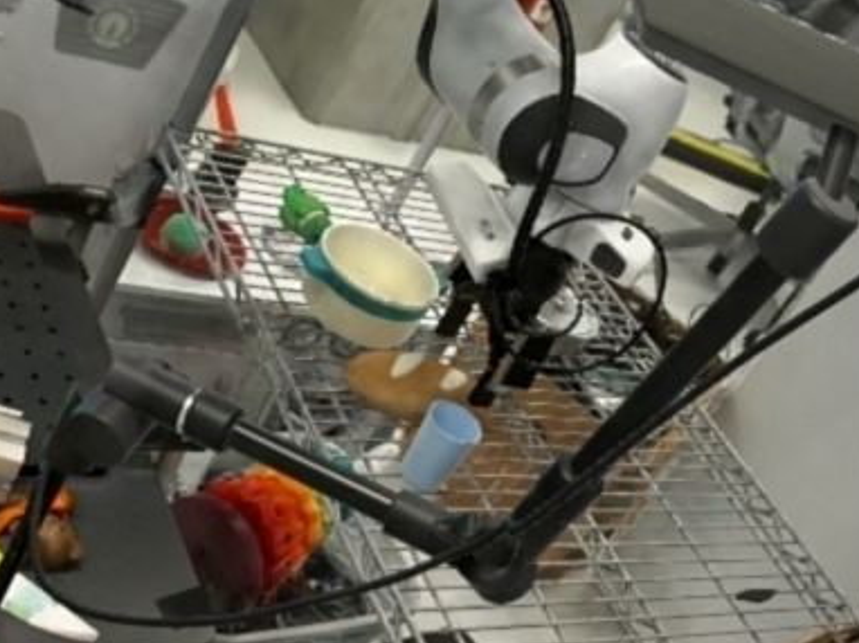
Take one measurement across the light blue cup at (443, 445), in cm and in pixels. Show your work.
True span ≈ 7.9 cm
Edges: (420, 492), (463, 407)
Span in pixels = sqrt((463 - 420)^2 + (492 - 407)^2) = 95 px
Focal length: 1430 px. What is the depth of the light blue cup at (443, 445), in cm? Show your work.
Depth = focal length * true span / span in pixels = 1430 * 7.9 / 95 = 118.9 cm
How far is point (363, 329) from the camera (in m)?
1.328
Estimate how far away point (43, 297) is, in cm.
109.4
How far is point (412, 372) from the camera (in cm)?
125.5
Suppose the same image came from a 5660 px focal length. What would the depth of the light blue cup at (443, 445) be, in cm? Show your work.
Depth = focal length * true span / span in pixels = 5660 * 7.9 / 95 = 470.7 cm
